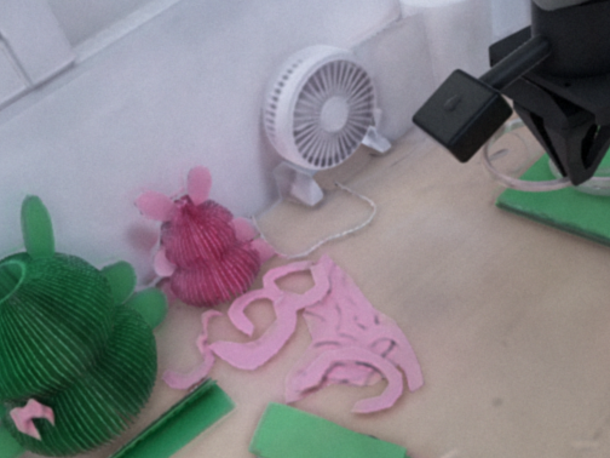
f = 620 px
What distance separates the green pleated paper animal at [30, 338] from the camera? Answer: 0.396 metres
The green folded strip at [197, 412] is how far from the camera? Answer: 0.457 metres
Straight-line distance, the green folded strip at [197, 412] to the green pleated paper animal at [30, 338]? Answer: 0.134 metres
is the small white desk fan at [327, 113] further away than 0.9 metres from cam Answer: no
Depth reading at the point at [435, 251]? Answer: 0.511 metres
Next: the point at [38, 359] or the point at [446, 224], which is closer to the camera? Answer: the point at [38, 359]
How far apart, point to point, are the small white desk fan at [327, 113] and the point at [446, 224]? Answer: 0.145 metres
